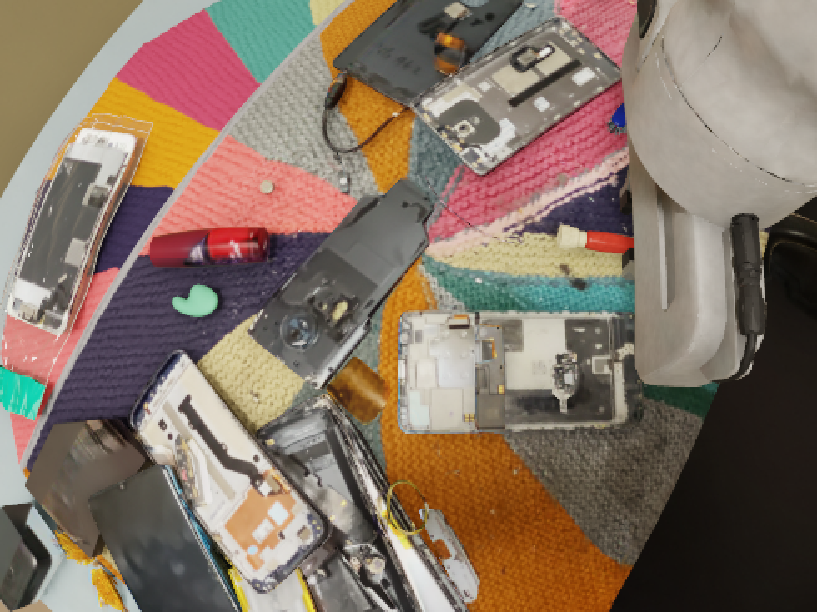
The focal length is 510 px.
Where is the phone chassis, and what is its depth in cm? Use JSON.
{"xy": [606, 362], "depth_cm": 31.3}
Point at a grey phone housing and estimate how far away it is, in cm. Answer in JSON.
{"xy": [471, 114], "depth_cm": 33.6}
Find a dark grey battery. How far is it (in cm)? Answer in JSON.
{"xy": [332, 591], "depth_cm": 28.3}
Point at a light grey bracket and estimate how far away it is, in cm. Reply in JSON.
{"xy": [452, 552], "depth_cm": 29.8}
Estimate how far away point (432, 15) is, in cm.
35.3
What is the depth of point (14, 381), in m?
0.30
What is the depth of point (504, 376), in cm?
31.2
